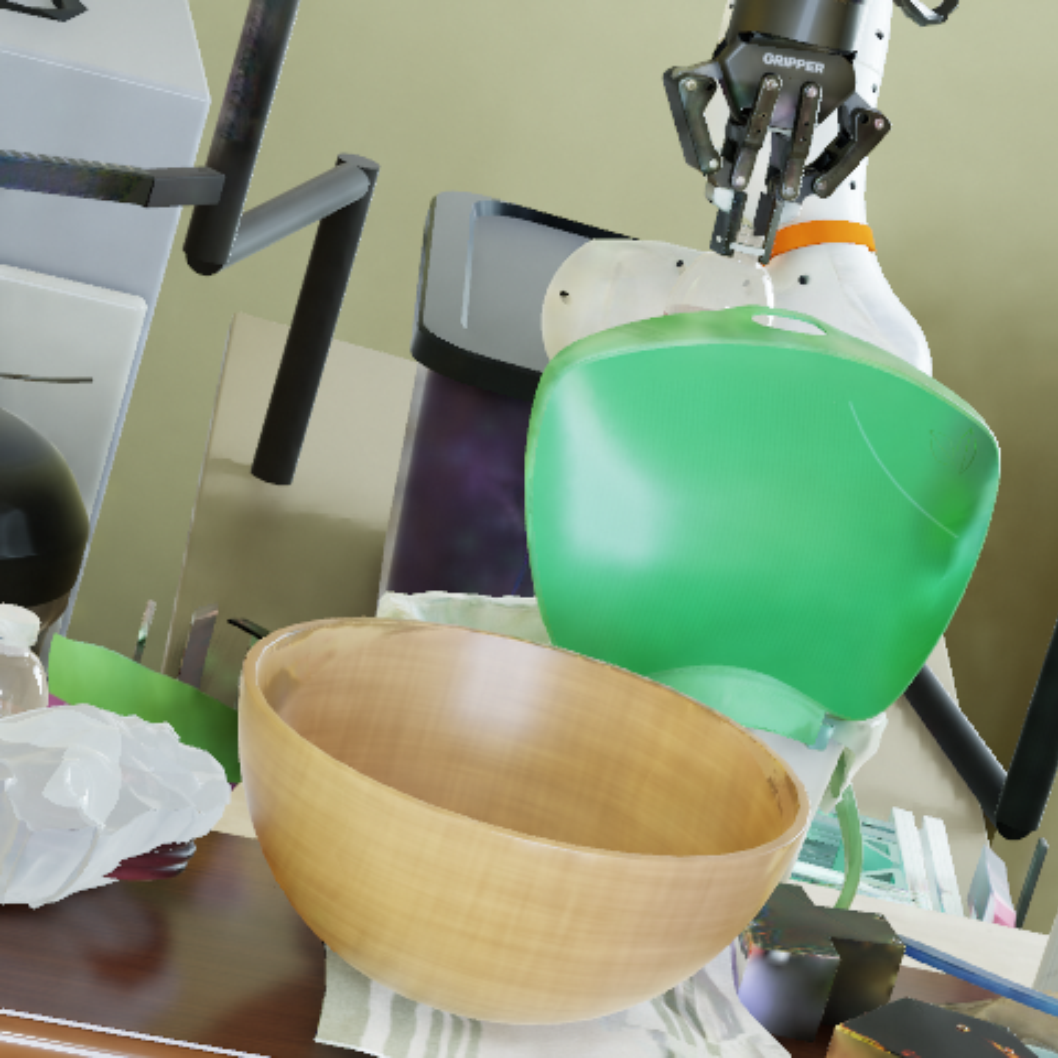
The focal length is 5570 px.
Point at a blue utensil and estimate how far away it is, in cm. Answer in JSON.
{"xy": [1052, 1003], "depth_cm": 281.6}
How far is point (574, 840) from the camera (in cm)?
279.1
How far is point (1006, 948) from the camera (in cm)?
345.4
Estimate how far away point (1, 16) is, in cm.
487.0
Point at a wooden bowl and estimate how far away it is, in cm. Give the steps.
Location: (490, 754)
Opposite edges: (240, 761), (768, 899)
Size in the image = √((768 − 240)² + (899 − 761)²) = 546 px
True size ≈ 25.7 cm
Distance = focal length × true size ÷ size in the image = 5570 × 25.7 ÷ 546 = 262.2 cm
